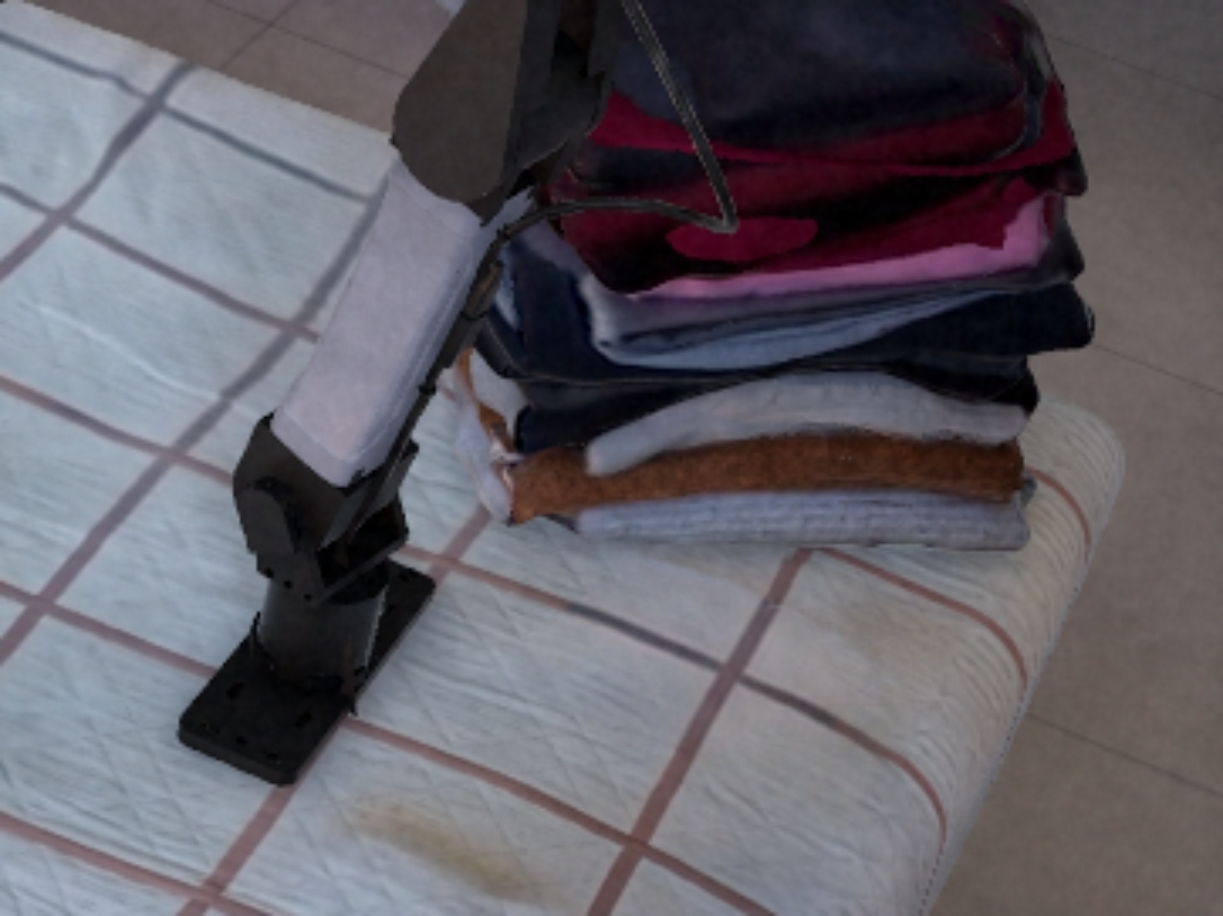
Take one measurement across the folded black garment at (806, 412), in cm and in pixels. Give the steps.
Real span ~ 30.1 cm
Edge pixels: (517, 388), (1019, 431)
Apparent span = sqrt((1019 - 517)**2 + (431 - 388)**2) = 504 px
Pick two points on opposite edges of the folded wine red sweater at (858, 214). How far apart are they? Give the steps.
Real span ~ 26.3 cm
Edge pixels: (634, 263), (1084, 166)
Apparent span = sqrt((1084 - 634)**2 + (263 - 166)**2) = 460 px
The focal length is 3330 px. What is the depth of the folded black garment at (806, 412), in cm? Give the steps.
Depth = focal length * real span / apparent span = 3330 * 30.1 / 504 = 198.9 cm
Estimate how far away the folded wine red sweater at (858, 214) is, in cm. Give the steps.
Depth = focal length * real span / apparent span = 3330 * 26.3 / 460 = 190.4 cm
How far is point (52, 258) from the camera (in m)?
2.069
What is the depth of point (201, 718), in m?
1.735
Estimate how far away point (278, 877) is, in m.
1.661
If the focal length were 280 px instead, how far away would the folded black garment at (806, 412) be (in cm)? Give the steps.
Depth = focal length * real span / apparent span = 280 * 30.1 / 504 = 16.7 cm
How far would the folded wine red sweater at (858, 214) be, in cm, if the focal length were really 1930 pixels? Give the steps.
Depth = focal length * real span / apparent span = 1930 * 26.3 / 460 = 110.3 cm
